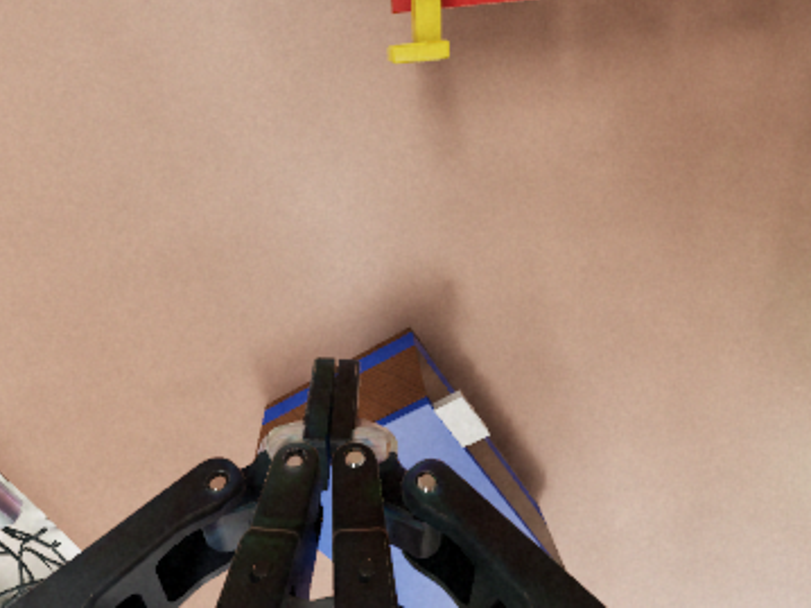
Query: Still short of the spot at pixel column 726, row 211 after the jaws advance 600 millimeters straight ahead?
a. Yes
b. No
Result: b.
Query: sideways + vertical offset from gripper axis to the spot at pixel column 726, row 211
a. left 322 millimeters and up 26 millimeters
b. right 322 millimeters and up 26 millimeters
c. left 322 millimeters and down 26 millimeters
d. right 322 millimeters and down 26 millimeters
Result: d.
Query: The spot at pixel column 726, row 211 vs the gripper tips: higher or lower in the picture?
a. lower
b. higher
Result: b.
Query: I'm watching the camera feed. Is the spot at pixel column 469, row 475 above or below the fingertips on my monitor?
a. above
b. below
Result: b.
